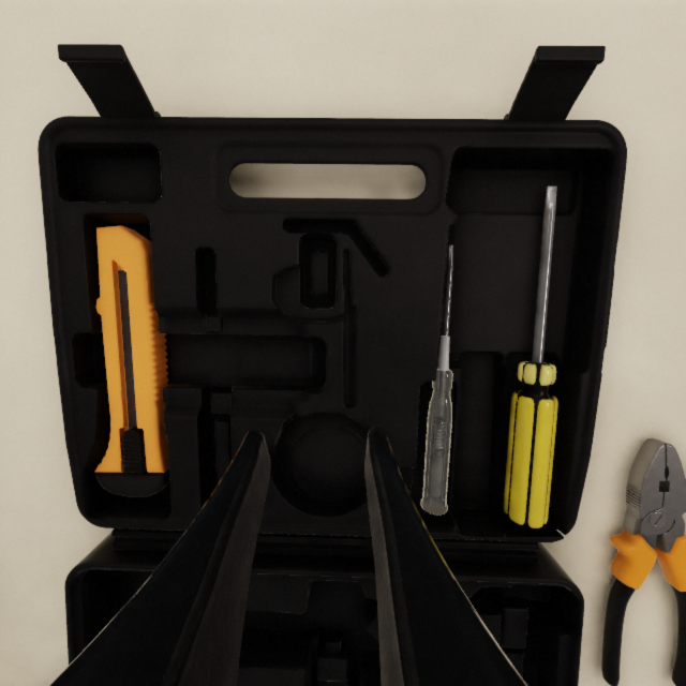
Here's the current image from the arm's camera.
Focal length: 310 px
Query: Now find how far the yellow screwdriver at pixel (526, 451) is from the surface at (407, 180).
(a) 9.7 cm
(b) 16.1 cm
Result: b
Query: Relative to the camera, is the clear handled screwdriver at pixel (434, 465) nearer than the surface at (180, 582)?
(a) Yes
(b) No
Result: b
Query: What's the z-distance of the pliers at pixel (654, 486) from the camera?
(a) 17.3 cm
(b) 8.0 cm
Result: a
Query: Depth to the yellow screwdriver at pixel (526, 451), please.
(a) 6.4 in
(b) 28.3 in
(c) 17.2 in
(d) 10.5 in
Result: a
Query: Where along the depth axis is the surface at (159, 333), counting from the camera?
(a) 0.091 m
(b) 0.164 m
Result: b
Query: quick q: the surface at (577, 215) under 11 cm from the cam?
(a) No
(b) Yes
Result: a
